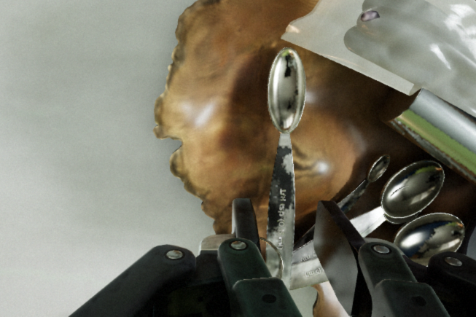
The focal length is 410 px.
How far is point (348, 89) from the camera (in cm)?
23.0
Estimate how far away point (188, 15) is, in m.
0.184
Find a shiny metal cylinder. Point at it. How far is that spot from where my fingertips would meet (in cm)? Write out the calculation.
Where the fingertips would meet: pixel (281, 220), depth ≈ 16.6 cm
Shiny metal cylinder: pixel (456, 143), depth ≈ 20.8 cm
Ahead = object depth - fingertip depth = 20.8 - 16.6 = 4.2 cm
Right of the fingertips ≈ 9.5 cm
Down from the fingertips ≈ -3.1 cm
Straight-line distance = √(ahead² + right² + down²) = √(4.2² + 9.5² + (-3.1)²) = 10.8 cm
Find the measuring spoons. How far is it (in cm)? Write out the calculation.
Location: (302, 263)
Edges: (271, 62), (297, 288)
Size in the image = √((297 - 271)² + (288 - 62)²) = 227 px
True size ≈ 11.9 cm
Distance = focal length × true size / size in the image = 410 × 11.9 / 227 = 21.5 cm
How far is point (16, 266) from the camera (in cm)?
27.0
